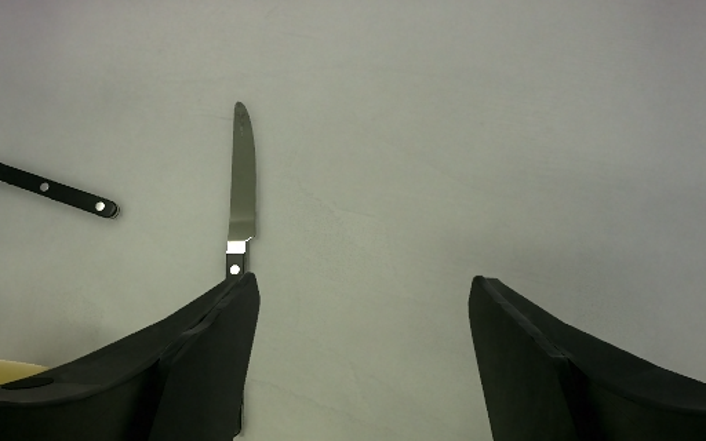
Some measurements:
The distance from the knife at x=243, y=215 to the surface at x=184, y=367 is 11 inches.
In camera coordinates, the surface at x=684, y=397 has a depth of 3 inches.
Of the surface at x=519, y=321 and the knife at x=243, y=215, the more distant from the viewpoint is the knife at x=243, y=215.
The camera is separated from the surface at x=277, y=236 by 14 inches.
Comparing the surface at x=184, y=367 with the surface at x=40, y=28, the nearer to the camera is the surface at x=184, y=367.
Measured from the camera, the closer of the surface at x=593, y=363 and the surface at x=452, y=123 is the surface at x=593, y=363.
